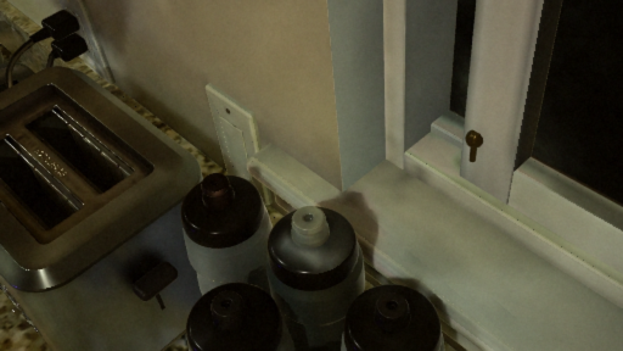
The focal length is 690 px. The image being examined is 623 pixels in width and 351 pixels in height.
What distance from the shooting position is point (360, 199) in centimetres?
55.8

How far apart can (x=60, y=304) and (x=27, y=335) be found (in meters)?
0.212

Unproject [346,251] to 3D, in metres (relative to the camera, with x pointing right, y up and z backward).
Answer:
(0.024, -0.052, -0.474)

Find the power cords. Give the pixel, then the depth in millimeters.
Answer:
(11,62), 775 millimeters

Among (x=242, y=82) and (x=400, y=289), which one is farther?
(x=242, y=82)

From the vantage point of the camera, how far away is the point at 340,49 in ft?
1.534

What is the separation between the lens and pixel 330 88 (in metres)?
0.488

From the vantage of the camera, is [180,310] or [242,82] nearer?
[242,82]

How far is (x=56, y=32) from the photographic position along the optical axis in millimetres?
781

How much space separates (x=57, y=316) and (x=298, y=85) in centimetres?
27.7

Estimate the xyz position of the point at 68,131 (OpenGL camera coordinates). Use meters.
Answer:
(-0.260, 0.048, -0.738)

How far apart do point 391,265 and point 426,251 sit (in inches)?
1.14

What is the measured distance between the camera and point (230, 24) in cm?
54.6

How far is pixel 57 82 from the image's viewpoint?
709 mm

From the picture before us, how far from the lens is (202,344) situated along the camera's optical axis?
46.0 centimetres

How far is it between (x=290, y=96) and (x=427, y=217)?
14.3 cm

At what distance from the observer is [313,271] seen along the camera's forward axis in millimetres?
466

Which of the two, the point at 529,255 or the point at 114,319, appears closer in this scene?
the point at 529,255
